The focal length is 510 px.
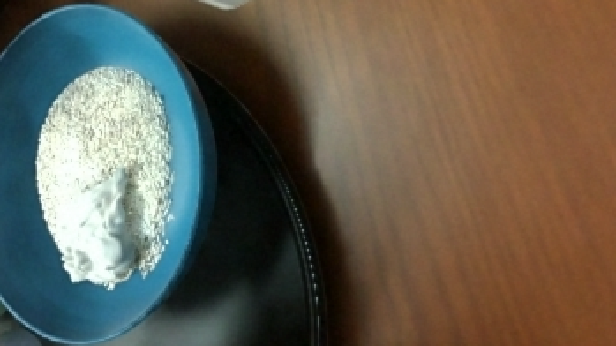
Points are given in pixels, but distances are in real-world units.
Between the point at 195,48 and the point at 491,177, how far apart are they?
0.200 meters

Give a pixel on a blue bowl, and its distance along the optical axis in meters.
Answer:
(6,258), 0.342 meters

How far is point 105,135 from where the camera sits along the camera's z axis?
0.331 m

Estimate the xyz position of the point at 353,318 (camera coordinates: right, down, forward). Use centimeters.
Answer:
(2.4, 7.9, 28.4)

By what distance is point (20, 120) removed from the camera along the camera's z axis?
355 millimetres

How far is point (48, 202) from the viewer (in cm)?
35.8

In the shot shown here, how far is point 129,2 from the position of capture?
1.161 feet

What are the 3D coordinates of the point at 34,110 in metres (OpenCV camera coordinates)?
(-0.199, -0.045, 0.357)

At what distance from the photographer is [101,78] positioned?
1.116 feet

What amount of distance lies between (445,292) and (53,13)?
279mm

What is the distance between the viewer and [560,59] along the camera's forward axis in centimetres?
24.4

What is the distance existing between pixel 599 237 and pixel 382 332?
11.4 centimetres

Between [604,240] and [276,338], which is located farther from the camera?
[276,338]

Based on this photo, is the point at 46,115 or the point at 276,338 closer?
the point at 276,338

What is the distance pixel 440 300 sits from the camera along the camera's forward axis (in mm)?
266

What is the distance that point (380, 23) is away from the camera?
279 millimetres

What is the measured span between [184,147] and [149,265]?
80 mm

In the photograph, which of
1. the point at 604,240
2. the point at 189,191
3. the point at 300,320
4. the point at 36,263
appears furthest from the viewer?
the point at 36,263
